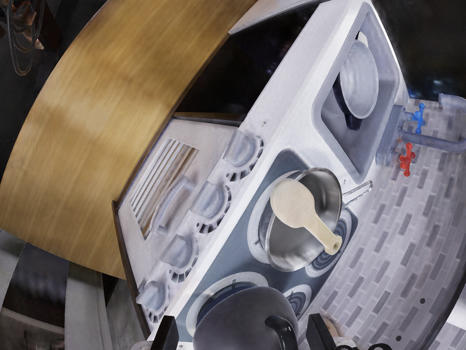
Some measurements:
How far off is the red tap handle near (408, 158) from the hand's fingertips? ~34.7 centimeters
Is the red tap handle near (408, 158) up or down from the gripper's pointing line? up
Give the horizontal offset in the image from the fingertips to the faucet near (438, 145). right: 32.2 centimeters
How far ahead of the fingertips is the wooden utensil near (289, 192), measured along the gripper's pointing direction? ~6.1 centimeters
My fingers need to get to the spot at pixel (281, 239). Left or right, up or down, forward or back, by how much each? right: 5.1 centimeters, up: 2.1 centimeters, forward: 11.9 centimeters
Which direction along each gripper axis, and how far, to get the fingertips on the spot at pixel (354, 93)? right: 21.4 centimeters, up: 23.9 centimeters, forward: 23.5 centimeters
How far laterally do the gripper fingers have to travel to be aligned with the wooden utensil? right: 4.4 centimeters
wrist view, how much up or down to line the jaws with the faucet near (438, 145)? up: 14.3 centimeters
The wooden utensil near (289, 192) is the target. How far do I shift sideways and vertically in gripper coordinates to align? right: 4.4 centimeters, up: 8.3 centimeters
